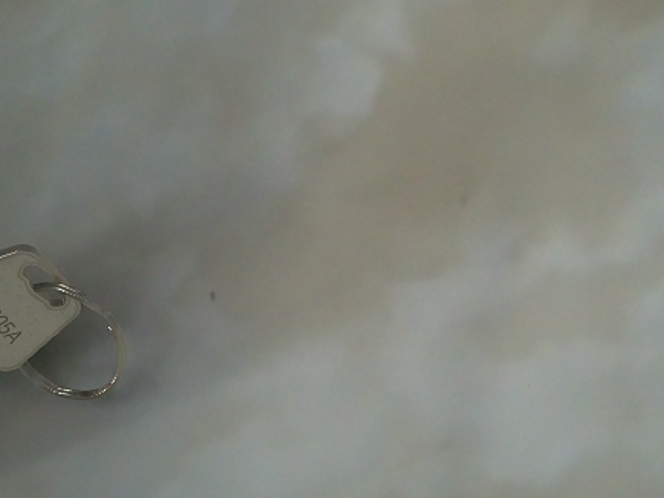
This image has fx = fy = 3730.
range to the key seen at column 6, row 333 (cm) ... 60.9
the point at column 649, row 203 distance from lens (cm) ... 59.7
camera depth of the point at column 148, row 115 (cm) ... 65.2
